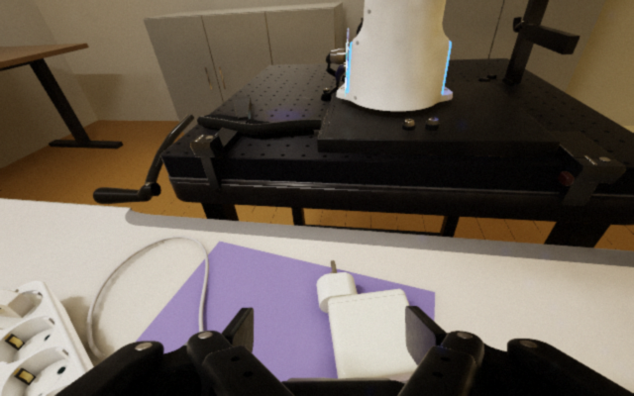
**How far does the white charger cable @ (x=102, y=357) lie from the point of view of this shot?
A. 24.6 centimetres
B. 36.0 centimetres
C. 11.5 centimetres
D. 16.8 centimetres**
A

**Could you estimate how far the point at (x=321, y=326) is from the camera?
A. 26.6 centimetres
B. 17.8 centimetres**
A

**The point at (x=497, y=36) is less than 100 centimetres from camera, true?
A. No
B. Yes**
A

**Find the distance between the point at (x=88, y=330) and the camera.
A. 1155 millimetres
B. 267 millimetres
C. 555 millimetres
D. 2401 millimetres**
B

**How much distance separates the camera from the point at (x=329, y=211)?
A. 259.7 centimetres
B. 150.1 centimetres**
B

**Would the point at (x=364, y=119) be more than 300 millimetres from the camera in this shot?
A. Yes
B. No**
A

